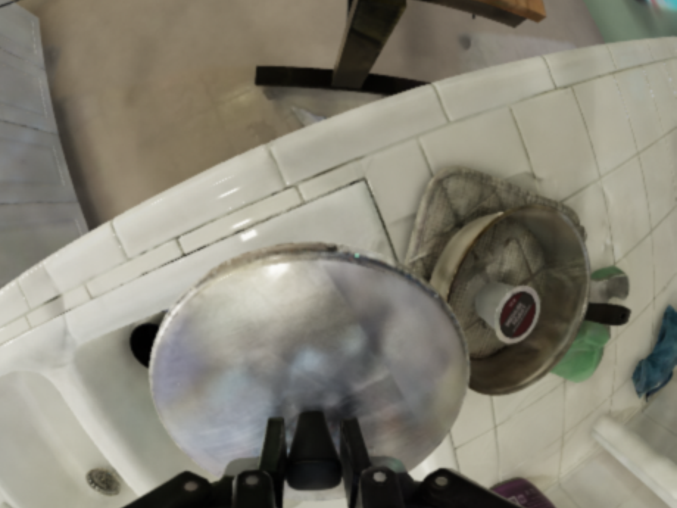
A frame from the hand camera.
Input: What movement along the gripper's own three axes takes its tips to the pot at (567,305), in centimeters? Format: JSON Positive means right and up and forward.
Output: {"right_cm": 24.5, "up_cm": 2.1, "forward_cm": 10.8}
